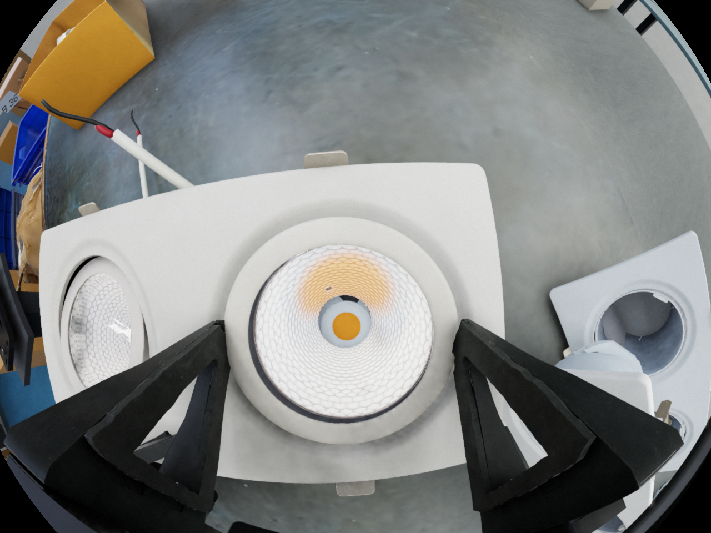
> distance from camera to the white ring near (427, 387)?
roughly 9.2 cm
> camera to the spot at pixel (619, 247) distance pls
roughly 20.0 cm
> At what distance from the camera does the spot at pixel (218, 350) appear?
roughly 8.3 cm
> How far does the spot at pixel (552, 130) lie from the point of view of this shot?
roughly 21.0 cm
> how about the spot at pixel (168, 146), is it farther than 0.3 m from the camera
no
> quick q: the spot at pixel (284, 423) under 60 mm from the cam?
no
